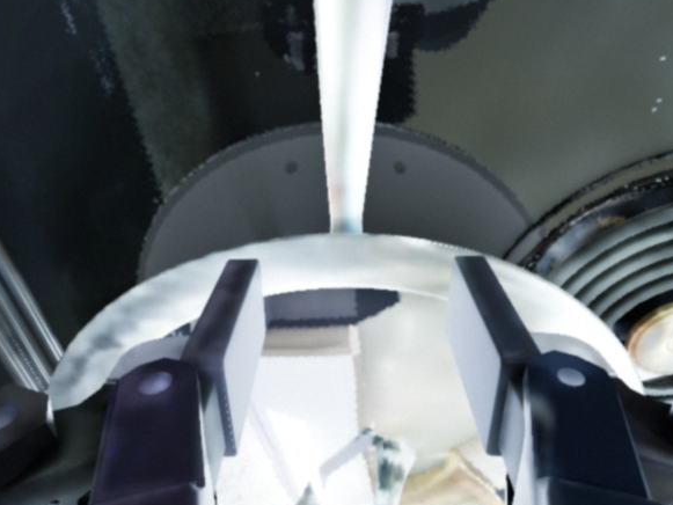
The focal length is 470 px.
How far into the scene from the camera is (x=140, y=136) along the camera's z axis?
0.742 feet

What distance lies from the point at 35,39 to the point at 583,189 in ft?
0.87

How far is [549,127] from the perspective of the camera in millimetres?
221

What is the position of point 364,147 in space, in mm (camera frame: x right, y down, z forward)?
(9, -35, 154)

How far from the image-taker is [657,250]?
0.24m

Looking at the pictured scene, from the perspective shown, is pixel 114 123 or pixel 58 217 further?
pixel 58 217

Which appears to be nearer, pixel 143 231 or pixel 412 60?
pixel 412 60

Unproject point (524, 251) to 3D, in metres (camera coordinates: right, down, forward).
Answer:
(0.103, -0.001, 0.257)

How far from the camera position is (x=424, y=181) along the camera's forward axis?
237 mm

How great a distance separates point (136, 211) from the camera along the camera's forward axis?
250 mm

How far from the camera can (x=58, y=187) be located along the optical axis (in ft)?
0.80

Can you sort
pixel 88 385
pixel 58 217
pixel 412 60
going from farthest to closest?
pixel 58 217, pixel 88 385, pixel 412 60

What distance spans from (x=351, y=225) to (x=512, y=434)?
0.12 meters

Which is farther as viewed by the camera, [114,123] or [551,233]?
[551,233]

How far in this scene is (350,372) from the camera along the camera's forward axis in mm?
218

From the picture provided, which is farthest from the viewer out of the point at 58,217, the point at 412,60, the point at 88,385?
the point at 58,217

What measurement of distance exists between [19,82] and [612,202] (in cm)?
30.9

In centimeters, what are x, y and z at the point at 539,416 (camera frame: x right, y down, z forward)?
(2.6, 2.1, 6.1)

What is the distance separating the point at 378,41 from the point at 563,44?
11.9 cm

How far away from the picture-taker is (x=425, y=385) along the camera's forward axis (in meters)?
0.22

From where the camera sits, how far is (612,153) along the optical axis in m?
0.23

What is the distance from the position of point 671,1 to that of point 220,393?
232 millimetres

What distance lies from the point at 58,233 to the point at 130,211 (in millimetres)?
44
